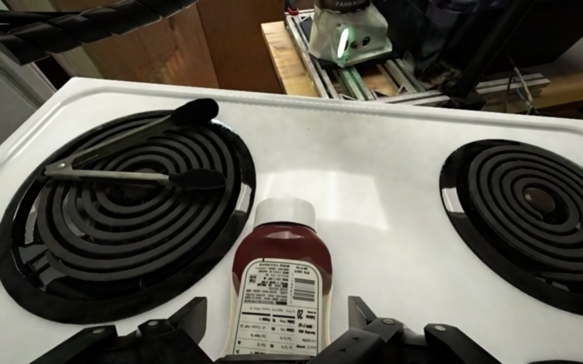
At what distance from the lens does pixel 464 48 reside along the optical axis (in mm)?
530

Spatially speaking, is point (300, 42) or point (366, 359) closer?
point (366, 359)

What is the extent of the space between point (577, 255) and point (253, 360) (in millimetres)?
290

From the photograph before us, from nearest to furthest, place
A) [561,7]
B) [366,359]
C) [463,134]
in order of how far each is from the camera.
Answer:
[366,359], [463,134], [561,7]

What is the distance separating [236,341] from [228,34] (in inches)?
59.15

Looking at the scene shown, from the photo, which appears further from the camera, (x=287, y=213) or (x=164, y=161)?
(x=164, y=161)

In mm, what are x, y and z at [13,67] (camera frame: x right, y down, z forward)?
(-530, -219, 454)

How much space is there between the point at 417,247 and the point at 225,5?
142.0cm

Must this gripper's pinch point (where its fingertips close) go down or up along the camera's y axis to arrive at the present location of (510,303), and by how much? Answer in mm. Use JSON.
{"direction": "down", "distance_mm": 20}

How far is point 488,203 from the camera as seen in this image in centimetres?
23.3

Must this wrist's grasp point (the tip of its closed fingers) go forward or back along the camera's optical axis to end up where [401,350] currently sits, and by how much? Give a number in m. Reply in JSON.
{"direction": "back", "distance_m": 0.063}

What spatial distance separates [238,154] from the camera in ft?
0.890

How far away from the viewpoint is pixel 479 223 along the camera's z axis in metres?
0.268

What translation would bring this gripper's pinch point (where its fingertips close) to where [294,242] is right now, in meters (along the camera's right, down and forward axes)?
(0.011, -0.038, 0.011)

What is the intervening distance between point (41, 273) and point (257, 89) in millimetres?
1493

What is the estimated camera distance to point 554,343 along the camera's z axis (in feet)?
0.593

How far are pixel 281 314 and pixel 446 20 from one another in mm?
595

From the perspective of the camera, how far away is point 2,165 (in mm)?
263

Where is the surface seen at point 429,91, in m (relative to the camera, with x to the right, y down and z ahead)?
(0.320, -0.209, 0.552)

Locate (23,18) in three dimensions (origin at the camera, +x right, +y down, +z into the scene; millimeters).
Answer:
(-89, -55, 80)

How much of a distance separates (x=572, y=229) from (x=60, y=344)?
36.8 cm

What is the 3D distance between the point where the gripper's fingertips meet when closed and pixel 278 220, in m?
0.056

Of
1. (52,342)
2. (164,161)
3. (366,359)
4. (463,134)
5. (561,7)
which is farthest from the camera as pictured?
(561,7)

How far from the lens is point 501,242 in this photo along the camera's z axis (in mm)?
257

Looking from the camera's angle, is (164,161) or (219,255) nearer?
(219,255)

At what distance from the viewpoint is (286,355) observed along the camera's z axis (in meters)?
0.083

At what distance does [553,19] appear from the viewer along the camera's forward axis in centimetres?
52.6
